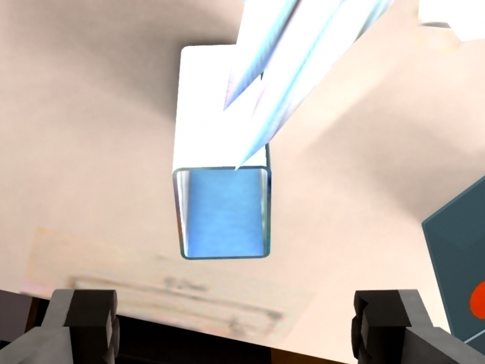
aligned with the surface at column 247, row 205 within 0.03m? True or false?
True
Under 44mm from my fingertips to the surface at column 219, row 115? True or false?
False
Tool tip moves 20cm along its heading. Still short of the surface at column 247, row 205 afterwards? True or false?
False
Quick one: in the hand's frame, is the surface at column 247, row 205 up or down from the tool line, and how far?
Down: 0.015m
